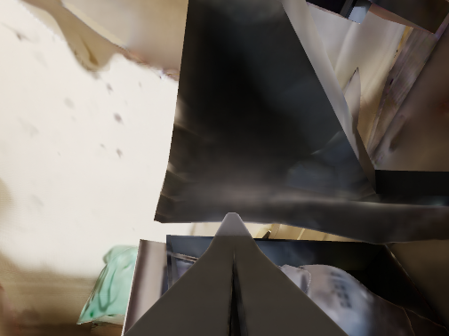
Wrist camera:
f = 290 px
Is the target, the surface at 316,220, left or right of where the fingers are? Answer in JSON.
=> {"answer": "right"}
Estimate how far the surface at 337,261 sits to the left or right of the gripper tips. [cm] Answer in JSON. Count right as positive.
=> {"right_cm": 16.5}
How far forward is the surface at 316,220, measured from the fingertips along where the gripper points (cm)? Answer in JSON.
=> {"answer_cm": 18.1}
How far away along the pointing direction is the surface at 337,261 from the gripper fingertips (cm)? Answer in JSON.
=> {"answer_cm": 22.5}
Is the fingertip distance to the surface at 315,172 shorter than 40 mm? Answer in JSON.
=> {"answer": false}
